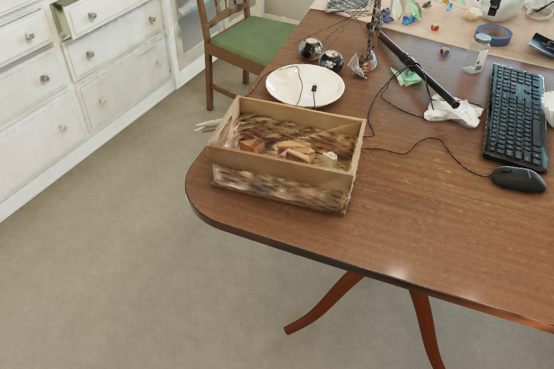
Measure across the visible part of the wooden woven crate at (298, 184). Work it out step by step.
True span ≈ 30.7 cm
Opposite edges: (210, 138), (357, 168)
Apparent span = √((357 − 210)² + (168 − 138)²) = 150 px
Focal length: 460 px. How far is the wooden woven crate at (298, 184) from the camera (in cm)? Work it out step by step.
Distance from the camera = focal length × true span ÷ apparent span = 460 × 30.7 ÷ 150 = 94.1 cm
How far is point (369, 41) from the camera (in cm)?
130.6
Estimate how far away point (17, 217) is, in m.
1.998
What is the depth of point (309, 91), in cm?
128.4
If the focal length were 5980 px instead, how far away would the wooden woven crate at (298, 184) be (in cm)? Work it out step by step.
Distance from the camera = focal length × true span ÷ apparent span = 5980 × 30.7 ÷ 150 = 1223.9 cm
